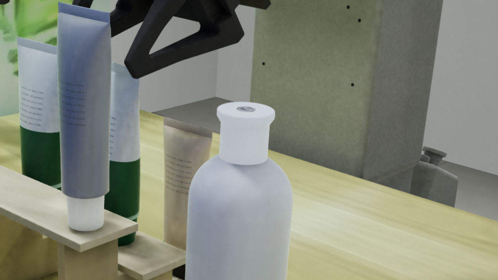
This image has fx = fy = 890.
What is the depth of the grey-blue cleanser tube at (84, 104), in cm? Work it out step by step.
True size: about 11.5 cm
Endpoints: (84, 7), (84, 199)
Size in the image = 199 - 7 = 192 px
Distance from the camera = focal length * true size / size in the image = 890 * 11.5 / 192 = 53.3 cm
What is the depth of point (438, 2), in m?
1.11
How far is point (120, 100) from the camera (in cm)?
59.5
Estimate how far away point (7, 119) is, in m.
1.18
